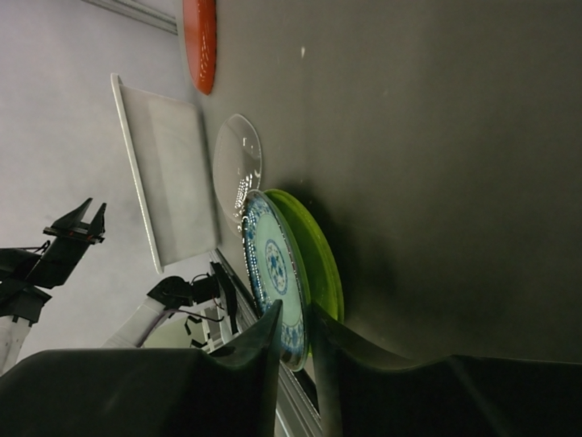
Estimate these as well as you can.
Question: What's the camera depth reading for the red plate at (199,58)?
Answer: 10.7 inches

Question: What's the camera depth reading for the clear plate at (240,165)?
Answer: 7.9 inches

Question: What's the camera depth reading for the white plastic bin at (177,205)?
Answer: 15.7 inches

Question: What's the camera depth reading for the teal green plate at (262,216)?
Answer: 6.8 inches

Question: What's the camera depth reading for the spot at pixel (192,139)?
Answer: 15.8 inches

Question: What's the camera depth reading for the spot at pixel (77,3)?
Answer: 17.6 inches

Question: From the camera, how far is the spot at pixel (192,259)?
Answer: 29.0 inches

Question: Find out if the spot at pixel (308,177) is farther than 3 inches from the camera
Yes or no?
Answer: yes

